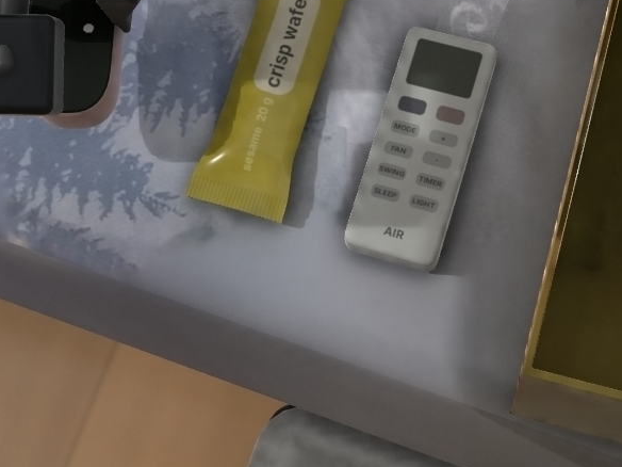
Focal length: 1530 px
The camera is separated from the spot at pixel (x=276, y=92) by 781 millimeters.
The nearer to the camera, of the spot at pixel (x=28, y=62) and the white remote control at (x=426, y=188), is the spot at pixel (x=28, y=62).
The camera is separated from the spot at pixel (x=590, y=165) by 771 millimeters.
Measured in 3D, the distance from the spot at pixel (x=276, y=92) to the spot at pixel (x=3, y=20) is 188 millimeters.
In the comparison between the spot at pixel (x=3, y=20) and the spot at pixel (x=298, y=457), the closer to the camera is the spot at pixel (x=3, y=20).
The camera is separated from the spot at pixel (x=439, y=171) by 762 millimeters.
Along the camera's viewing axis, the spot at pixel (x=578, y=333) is 750 millimeters out.
